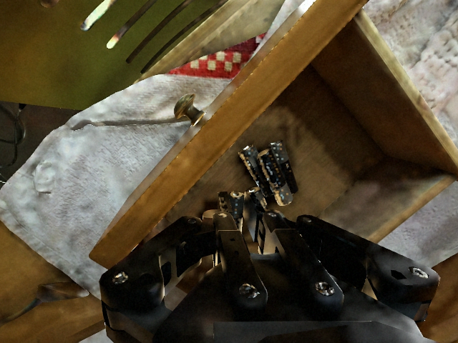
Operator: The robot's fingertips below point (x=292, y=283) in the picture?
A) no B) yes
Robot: A) no
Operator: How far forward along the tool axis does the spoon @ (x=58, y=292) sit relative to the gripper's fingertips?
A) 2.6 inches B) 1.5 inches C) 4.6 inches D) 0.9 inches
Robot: B) 1.5 inches
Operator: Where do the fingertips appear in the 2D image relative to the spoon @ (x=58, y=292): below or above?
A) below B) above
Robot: B) above
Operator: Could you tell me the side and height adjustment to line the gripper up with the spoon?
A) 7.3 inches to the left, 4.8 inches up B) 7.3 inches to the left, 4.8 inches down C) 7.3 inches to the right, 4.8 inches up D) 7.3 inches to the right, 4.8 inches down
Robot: B) 7.3 inches to the left, 4.8 inches down
